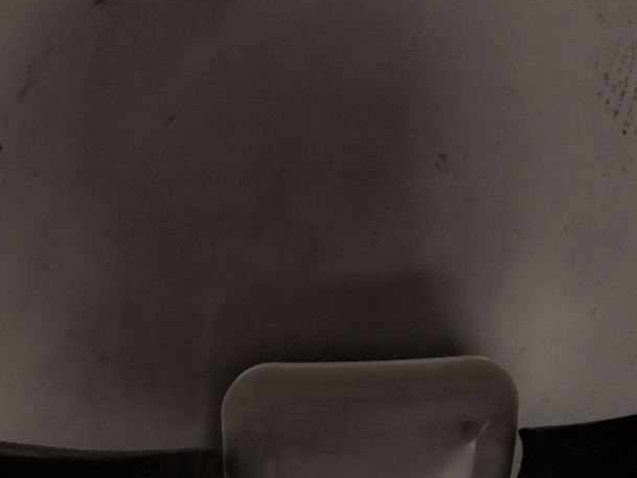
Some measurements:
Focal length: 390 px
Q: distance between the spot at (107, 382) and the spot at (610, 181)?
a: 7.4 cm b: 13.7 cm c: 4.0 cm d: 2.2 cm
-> b
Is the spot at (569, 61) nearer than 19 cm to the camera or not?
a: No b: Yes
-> b
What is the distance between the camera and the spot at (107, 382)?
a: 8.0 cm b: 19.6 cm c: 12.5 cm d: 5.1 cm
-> a
